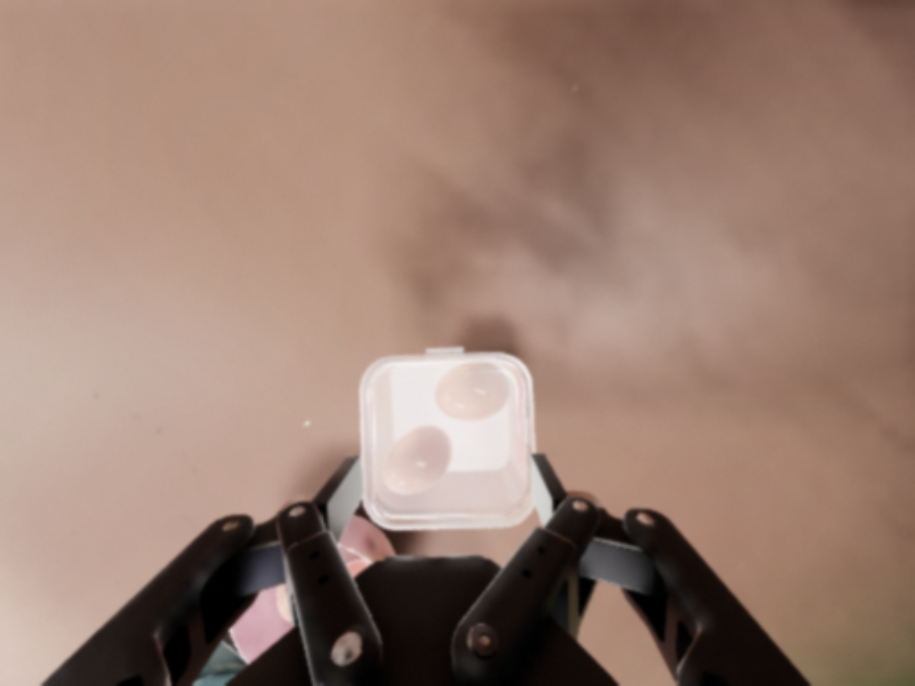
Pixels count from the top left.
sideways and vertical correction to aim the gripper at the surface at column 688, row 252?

Right by 17.7 centimetres / up by 12.7 centimetres

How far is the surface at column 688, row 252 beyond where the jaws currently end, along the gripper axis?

~7.0 centimetres

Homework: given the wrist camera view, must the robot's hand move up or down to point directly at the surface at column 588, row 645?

Down

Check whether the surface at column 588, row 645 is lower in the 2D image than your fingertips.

Yes

